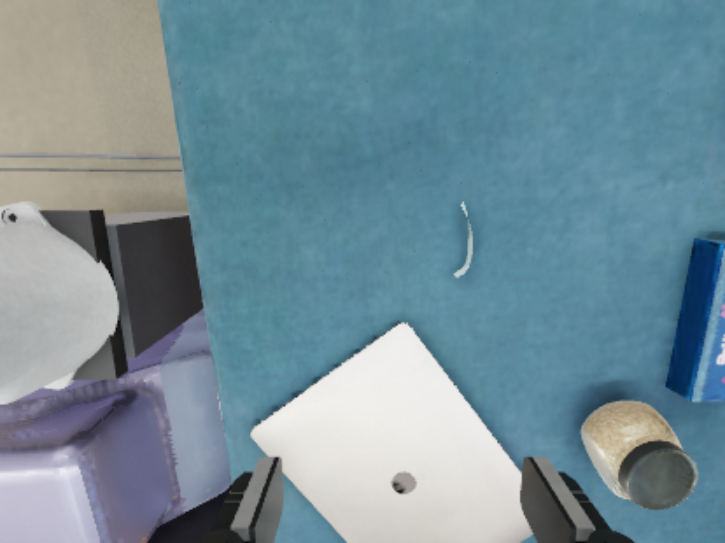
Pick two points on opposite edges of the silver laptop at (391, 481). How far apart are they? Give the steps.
Actual span: about 21.1 cm
Endpoints: (332, 526), (477, 416)
Span in the image = sqrt((477 - 332)^2 + (526 - 416)^2) = 182 px
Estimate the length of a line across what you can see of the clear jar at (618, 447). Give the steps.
Actual span: about 8.6 cm
Endpoints: (597, 469), (656, 410)
Span in the image = sqrt((656 - 597)^2 + (469 - 410)^2) = 83 px
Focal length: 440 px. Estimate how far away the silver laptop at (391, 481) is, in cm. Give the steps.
Depth = focal length * actual span / span in the image = 440 * 21.1 / 182 = 51.0 cm
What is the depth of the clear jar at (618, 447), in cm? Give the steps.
Depth = focal length * actual span / span in the image = 440 * 8.6 / 83 = 45.6 cm
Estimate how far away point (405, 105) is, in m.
0.413
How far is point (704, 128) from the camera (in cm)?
42.0
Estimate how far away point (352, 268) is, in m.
0.451
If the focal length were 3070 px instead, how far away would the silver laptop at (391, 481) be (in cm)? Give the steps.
Depth = focal length * actual span / span in the image = 3070 * 21.1 / 182 = 355.9 cm
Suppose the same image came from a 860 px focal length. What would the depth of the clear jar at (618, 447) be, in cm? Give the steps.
Depth = focal length * actual span / span in the image = 860 * 8.6 / 83 = 89.1 cm
